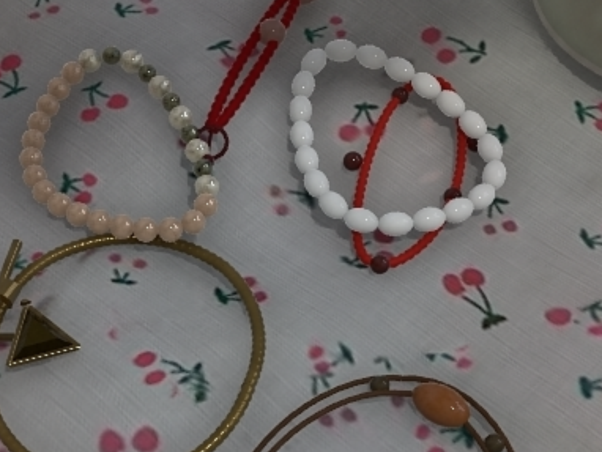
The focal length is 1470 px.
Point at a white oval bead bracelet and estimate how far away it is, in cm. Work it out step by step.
Pixel: (314, 63)
Edges: (294, 97), (488, 206)
Span in pixels = √((488 − 294)² + (206 − 97)²) = 223 px
Actual span ≈ 6.4 cm
Distance from the camera = focal length × actual span ÷ span in pixels = 1470 × 6.4 ÷ 223 = 42.2 cm
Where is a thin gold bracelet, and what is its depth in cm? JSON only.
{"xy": [27, 350], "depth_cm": 37.0}
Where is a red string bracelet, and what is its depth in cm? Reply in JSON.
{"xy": [397, 96], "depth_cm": 42.7}
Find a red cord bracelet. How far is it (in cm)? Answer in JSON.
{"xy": [274, 33], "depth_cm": 43.5}
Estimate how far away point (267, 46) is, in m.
0.434
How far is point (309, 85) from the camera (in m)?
0.425
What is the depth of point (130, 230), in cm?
39.4
